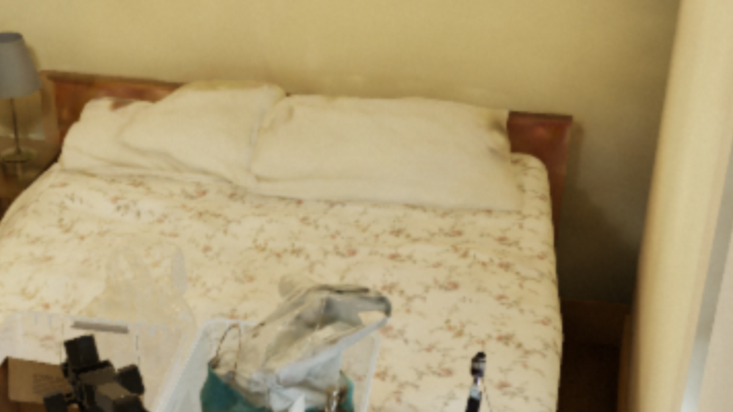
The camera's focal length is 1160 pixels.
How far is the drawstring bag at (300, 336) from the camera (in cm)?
230.4
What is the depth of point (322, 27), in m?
3.90
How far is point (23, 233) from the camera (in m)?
3.26
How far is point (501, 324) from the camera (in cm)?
294.0
